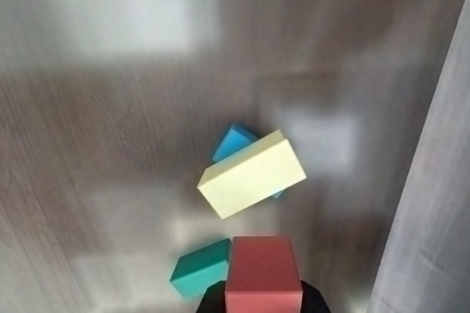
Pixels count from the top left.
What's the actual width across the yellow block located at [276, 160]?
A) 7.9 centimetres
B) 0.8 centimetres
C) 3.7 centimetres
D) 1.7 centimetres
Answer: C
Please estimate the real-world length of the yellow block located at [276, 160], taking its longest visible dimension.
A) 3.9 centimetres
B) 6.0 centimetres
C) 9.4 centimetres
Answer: B
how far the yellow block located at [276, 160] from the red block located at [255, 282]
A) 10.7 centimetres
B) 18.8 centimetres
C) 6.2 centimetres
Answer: C
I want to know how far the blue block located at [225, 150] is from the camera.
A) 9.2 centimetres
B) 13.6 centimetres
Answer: B
